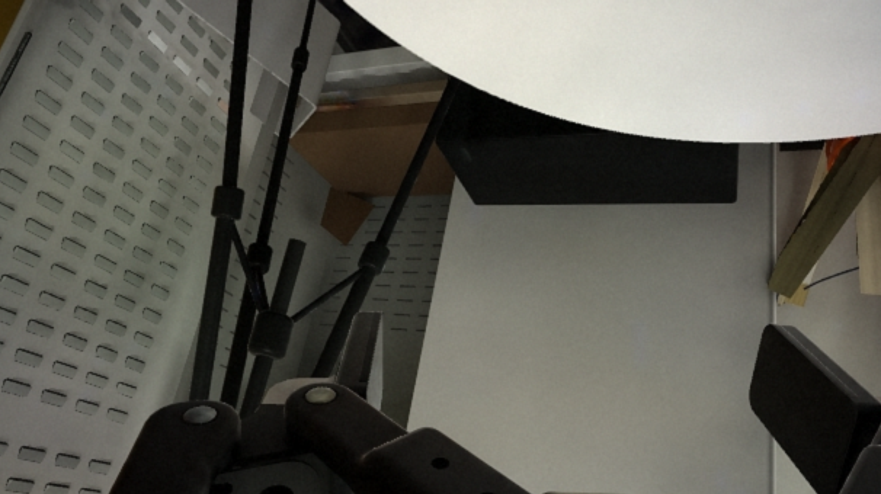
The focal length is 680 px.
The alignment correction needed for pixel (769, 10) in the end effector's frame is 16.8cm to the right and 8.0cm up.
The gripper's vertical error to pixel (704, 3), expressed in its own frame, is 8.4cm up.
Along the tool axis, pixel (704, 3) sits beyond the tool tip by 29.2cm.
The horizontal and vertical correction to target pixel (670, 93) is 13.8cm to the right and 2.4cm up.
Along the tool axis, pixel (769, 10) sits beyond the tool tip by 28.6cm.
